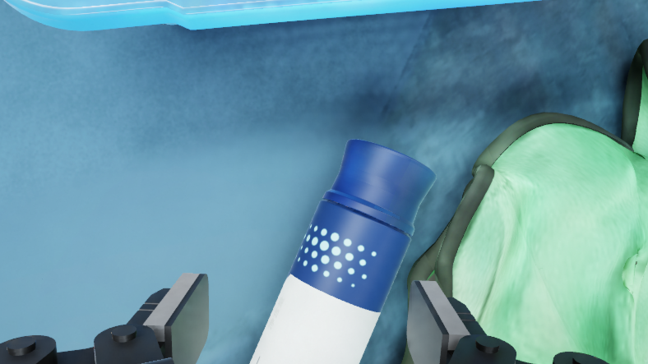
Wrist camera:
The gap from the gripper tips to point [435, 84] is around one hundred seventy millimetres.
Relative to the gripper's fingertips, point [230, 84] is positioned forty-four millimetres left, sixty-nine millimetres up and one hundred thirty-four millimetres forward.
